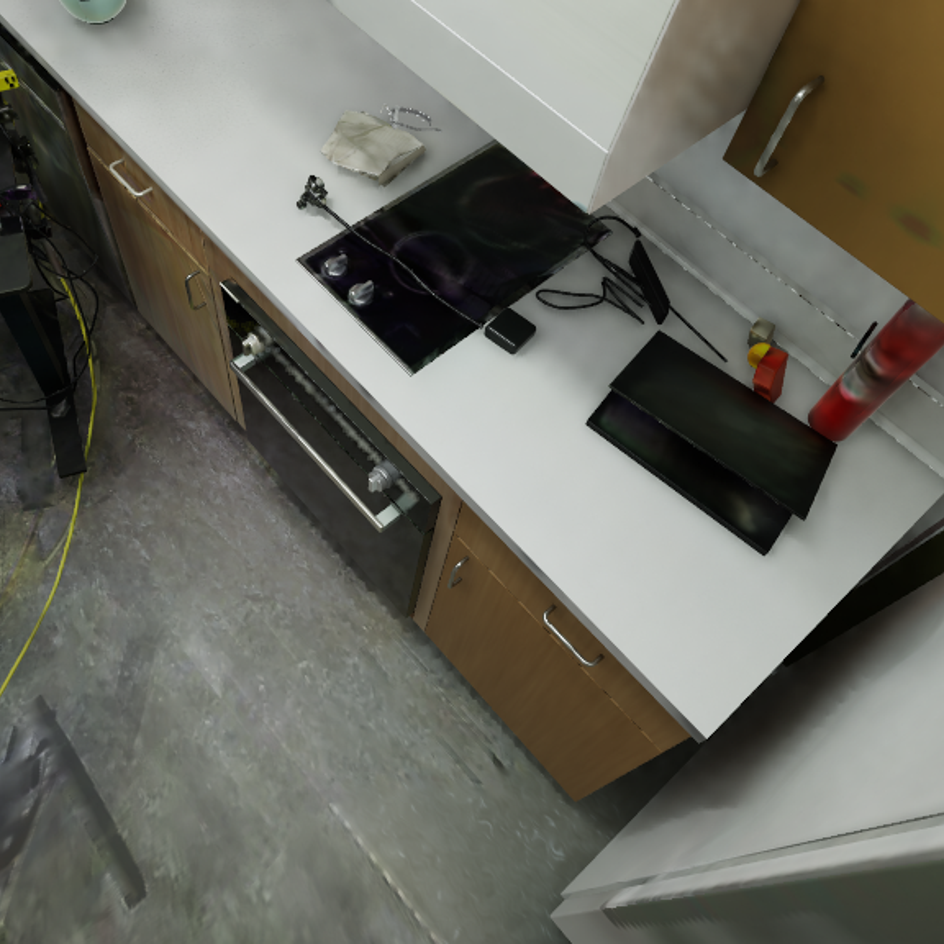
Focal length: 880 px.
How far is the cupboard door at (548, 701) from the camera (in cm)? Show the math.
Actual size ≈ 48.1 cm
Endpoints: (439, 584), (619, 777)
Apparent size = √((619 − 439)² + (777 − 584)²) = 264 px
Depth = focal length × actual size ÷ apparent size = 880 × 48.1 ÷ 264 = 160.3 cm
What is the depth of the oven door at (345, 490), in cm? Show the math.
Actual size ≈ 57.0 cm
Endpoints: (230, 360), (421, 576)
Apparent size = √((421 − 230)² + (576 − 360)²) = 288 px
Depth = focal length × actual size ÷ apparent size = 880 × 57.0 ÷ 288 = 174.2 cm
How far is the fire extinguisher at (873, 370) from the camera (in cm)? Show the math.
Actual size ≈ 8.8 cm
Endpoints: (853, 349), (894, 392)
Apparent size = √((894 − 853)² + (392 − 349)²) = 59 px
Depth = focal length × actual size ÷ apparent size = 880 × 8.8 ÷ 59 = 131.3 cm
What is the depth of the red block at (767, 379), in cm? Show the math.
Actual size ≈ 8.1 cm
Endpoints: (764, 398), (774, 347)
Apparent size = √((774 − 764)² + (398 − 347)²) = 52 px
Depth = focal length × actual size ÷ apparent size = 880 × 8.1 ÷ 52 = 137.1 cm
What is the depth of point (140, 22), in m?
1.796
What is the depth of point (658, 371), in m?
1.380
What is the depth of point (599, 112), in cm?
76.6
